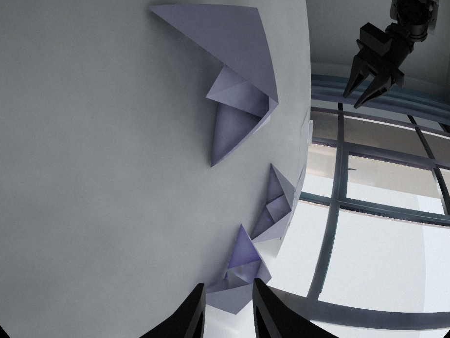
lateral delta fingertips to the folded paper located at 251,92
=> Right by 1.9 centimeters
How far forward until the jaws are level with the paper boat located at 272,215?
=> Approx. 26.9 centimeters
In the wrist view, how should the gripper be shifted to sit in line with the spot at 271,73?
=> Right by 2.5 centimeters, up by 11.4 centimeters
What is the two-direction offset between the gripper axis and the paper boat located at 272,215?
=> Right by 8.9 centimeters, down by 9.0 centimeters
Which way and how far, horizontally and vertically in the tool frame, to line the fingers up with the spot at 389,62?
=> Right by 25.4 centimeters, up by 19.1 centimeters
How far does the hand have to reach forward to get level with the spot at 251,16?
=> Approx. 4.6 centimeters
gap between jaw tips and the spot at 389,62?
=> Approx. 35.3 centimeters
